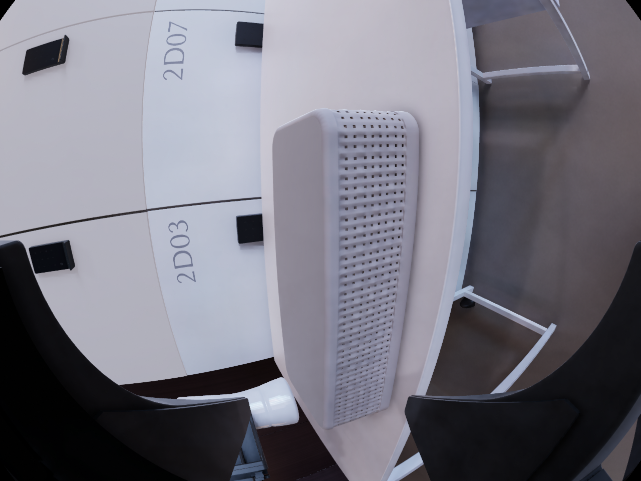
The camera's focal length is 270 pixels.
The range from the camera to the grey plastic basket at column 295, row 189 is 16 cm.
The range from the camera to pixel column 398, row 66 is 14 cm.
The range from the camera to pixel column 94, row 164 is 33 cm.
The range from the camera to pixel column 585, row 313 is 49 cm.
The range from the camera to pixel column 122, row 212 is 38 cm.
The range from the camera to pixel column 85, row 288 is 37 cm.
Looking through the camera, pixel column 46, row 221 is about 30 cm away.
